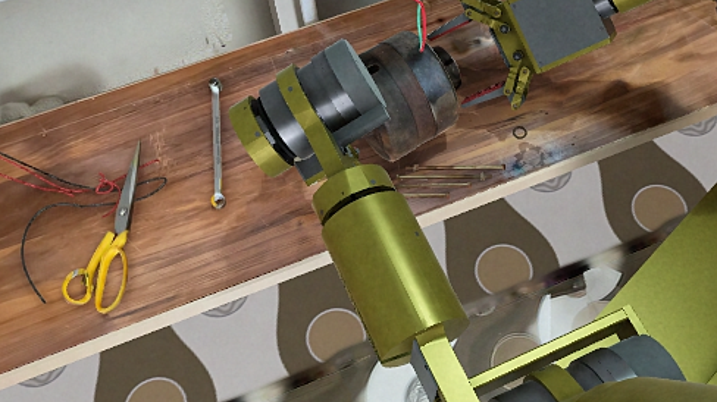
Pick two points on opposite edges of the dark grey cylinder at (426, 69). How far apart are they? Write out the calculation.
Actual span ≈ 12.2 cm
Edges: (405, 30), (456, 123)
Span in pixels = √((456 - 405)² + (123 - 30)²) = 106 px
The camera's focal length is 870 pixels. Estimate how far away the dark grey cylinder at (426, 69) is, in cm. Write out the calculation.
Depth = focal length · actual span / span in pixels = 870 · 12.2 / 106 = 100.1 cm
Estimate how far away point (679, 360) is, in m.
1.15
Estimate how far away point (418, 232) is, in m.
0.59
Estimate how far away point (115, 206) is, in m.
1.03
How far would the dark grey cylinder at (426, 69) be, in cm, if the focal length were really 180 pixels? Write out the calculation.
Depth = focal length · actual span / span in pixels = 180 · 12.2 / 106 = 20.7 cm
